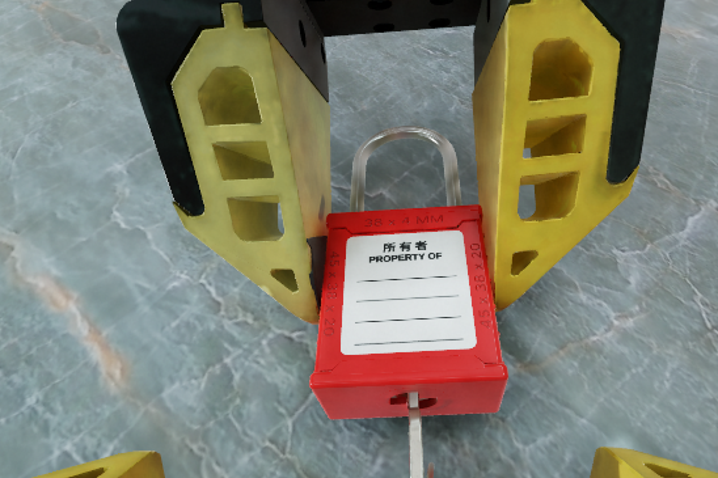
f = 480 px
### Along the tool's pointing axis, how far past the tip is the point at x=527, y=415? Roughly is fine.
That'd be 1 in.

### How big is the gap between the gripper tips and the point at x=56, y=59? Roughly is fine.
Roughly 10 in.

### At what distance from the camera does the red padlock located at x=429, y=296 appear? Roughly is fine.
Close to 4 in.

### how far from the point at x=527, y=360 are the gripper tips right now
Roughly is fine.
Something like 2 in.

### For alignment with the point at x=527, y=415, would you move the gripper left or right?
Right.

